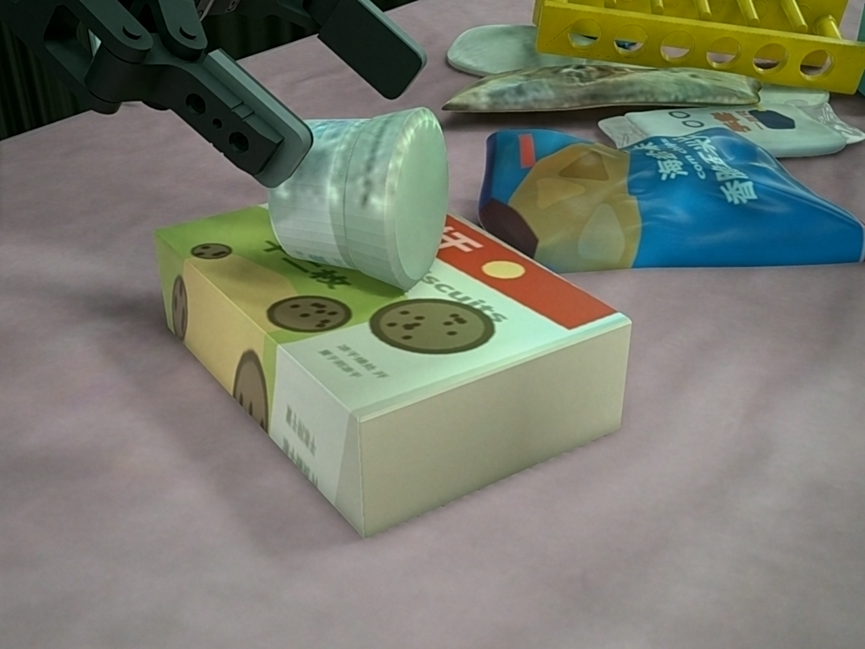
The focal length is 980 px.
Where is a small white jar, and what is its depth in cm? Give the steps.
Position in the image: (357, 179)
Endpoints: (354, 119), (363, 273)
Size in pixels = sqrt((363 - 354)^2 + (273 - 119)^2) = 154 px
Actual size ≈ 5.0 cm
Distance from the camera = focal length * actual size / size in pixels = 980 * 5.0 / 154 = 31.8 cm
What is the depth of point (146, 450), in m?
0.32
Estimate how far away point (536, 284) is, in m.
0.33
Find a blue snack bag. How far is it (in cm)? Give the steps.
Position in the image: (568, 176)
Endpoints: (478, 202), (823, 198)
Size in pixels = sqrt((823 - 478)^2 + (202 - 198)^2) = 345 px
Actual size ≈ 15.6 cm
Distance from the camera = focal length * actual size / size in pixels = 980 * 15.6 / 345 = 44.3 cm
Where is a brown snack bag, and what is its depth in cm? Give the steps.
Position in the image: (707, 92)
Endpoints: (460, 89), (760, 82)
Size in pixels = sqrt((760 - 460)^2 + (89 - 82)^2) = 300 px
Actual size ≈ 19.6 cm
Distance from the camera = focal length * actual size / size in pixels = 980 * 19.6 / 300 = 64.0 cm
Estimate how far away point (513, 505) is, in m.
0.29
